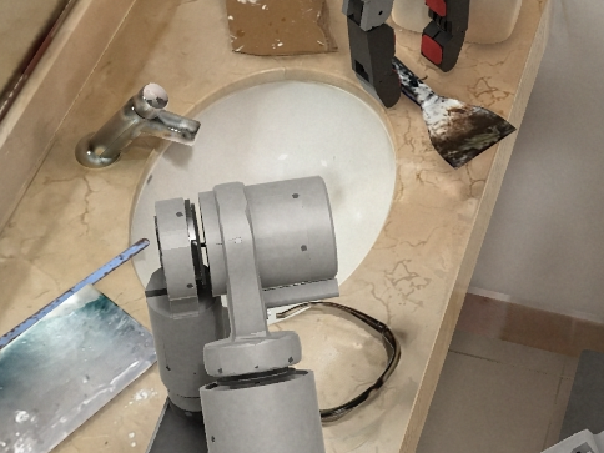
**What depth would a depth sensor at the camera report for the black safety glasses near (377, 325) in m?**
1.61 meters

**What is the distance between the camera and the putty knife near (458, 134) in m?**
1.82 meters

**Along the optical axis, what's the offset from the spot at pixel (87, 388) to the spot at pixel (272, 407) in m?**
-0.66 meters

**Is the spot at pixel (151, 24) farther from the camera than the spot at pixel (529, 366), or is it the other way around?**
the spot at pixel (529, 366)

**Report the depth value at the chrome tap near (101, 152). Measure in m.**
1.80 meters

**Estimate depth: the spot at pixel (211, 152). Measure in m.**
1.92 meters

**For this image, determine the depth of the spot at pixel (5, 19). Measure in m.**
1.69 meters

